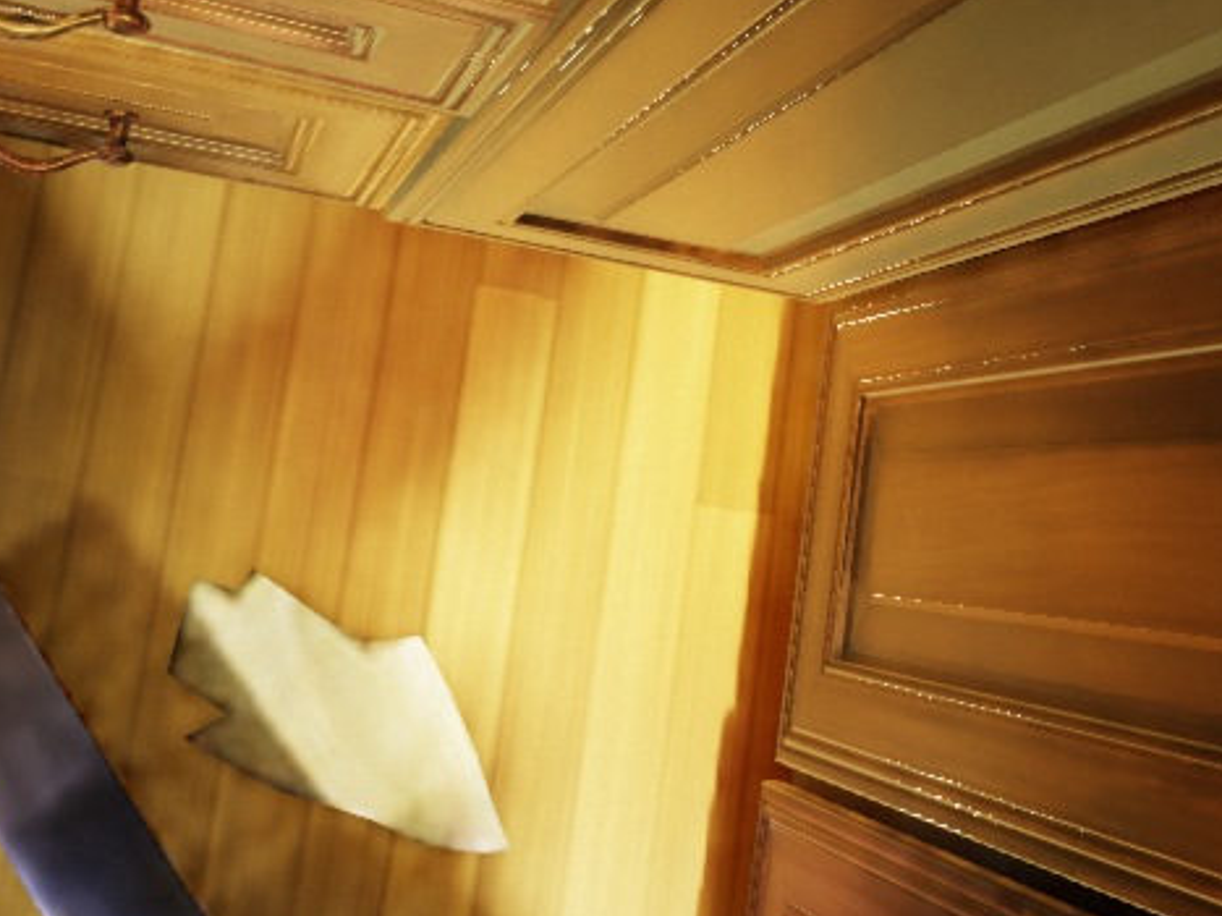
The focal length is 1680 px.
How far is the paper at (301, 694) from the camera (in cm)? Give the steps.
Real span: about 20.9 cm
Edge pixels: (175, 643), (481, 767)
Apparent span = sqrt((481 - 175)^2 + (767 - 643)^2) = 330 px
Depth = focal length * real span / apparent span = 1680 * 20.9 / 330 = 106.4 cm
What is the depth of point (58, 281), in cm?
105.6
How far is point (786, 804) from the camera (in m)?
0.956
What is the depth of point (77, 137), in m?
0.907
